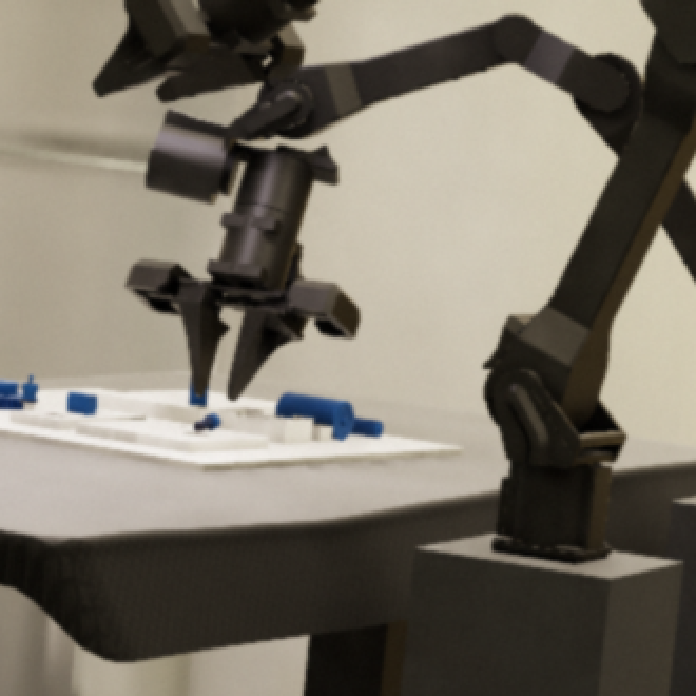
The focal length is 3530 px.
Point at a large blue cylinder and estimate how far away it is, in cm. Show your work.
Location: (336, 414)
Edge pixels: (276, 407), (354, 423)
Span in pixels = √((354 − 276)² + (423 − 407)²) = 80 px
Real span ≈ 6.6 cm
Distance = focal length × real span ÷ span in pixels = 3530 × 6.6 ÷ 80 = 291.2 cm
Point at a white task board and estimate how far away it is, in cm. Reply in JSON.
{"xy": [161, 418], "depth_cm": 293.9}
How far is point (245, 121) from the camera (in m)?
2.803
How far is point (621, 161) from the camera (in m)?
2.328
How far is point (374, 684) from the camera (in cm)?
324.8
